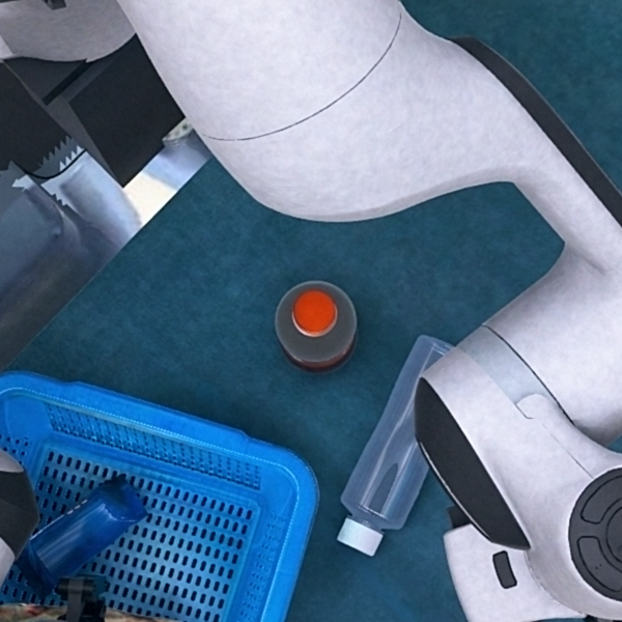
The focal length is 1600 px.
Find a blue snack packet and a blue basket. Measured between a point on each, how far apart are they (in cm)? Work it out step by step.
Blue snack packet: at (58, 558), depth ≈ 122.3 cm
Blue basket: at (283, 478), depth ≈ 119.8 cm
Gap across the image ≈ 18.6 cm
Depth gap = 122.3 - 119.8 = 2.5 cm
Distance = √(gap across the image² + depth gap²) = √(18.6² + 2.5²) = 18.8 cm
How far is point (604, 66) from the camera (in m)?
1.364
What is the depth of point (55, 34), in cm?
127.3
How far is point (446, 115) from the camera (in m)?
0.728
